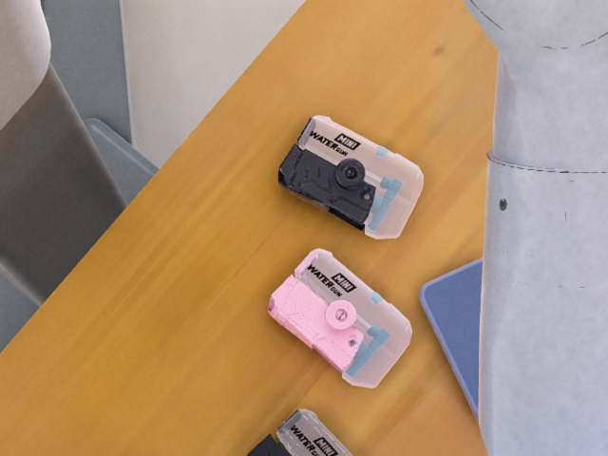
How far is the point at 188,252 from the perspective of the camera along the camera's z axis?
117.4 cm

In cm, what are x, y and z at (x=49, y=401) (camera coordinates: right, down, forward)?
(-17.6, 12.0, 115.3)

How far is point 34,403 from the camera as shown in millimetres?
1153

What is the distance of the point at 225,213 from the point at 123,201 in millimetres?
310

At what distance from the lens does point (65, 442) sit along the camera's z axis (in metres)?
1.147

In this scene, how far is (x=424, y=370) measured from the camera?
45.37 inches

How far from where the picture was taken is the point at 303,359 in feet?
3.792

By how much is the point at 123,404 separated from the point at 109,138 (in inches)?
27.35

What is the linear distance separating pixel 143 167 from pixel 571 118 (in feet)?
3.588

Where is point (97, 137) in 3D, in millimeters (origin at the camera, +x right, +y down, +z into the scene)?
(-224, -98, 1803)

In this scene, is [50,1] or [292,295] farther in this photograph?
[50,1]

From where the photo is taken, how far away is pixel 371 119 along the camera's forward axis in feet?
3.910

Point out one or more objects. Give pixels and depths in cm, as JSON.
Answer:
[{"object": "pink water gun", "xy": [372, 346], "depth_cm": 113.3}, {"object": "black water gun", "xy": [315, 172], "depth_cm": 115.8}]

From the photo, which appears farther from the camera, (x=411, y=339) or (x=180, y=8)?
(x=180, y=8)

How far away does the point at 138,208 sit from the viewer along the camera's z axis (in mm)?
1181

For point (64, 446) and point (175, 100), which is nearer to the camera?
point (64, 446)

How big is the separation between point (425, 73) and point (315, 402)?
0.250m

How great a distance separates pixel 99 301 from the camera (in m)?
1.168
